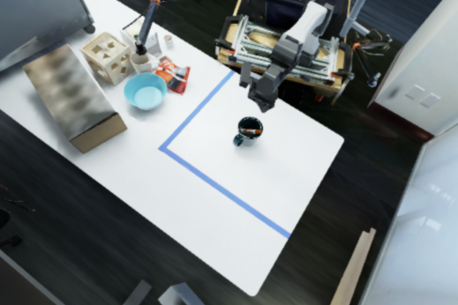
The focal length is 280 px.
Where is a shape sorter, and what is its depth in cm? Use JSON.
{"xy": [103, 38], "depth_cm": 120.0}
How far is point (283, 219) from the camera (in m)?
1.094
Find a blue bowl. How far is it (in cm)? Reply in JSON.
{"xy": [152, 96], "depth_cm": 126.1}
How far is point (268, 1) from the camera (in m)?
1.256
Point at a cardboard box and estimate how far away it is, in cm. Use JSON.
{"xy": [86, 105], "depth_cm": 105.9}
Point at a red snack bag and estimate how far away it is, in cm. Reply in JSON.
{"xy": [172, 74], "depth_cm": 123.7}
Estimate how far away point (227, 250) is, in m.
1.026
